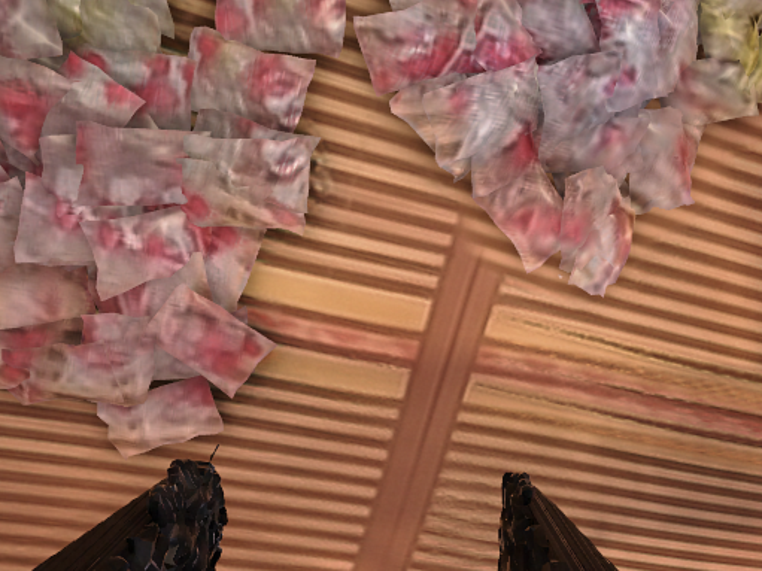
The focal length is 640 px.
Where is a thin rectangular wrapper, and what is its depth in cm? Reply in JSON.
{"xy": [143, 248], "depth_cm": 22.1}
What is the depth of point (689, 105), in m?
0.25
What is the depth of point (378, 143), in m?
0.25
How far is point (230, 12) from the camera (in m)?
0.22
